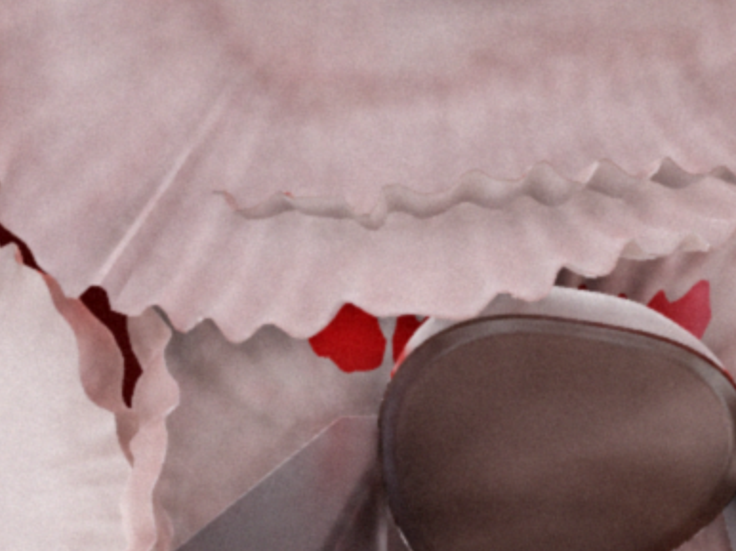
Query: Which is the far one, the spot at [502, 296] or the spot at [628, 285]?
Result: the spot at [628, 285]
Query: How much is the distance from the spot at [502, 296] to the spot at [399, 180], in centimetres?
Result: 1.7 centimetres
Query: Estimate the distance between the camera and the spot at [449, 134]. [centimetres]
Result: 11.3 centimetres
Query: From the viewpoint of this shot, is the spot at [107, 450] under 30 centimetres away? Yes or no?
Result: yes
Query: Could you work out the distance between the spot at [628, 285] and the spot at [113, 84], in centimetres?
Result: 5.8 centimetres
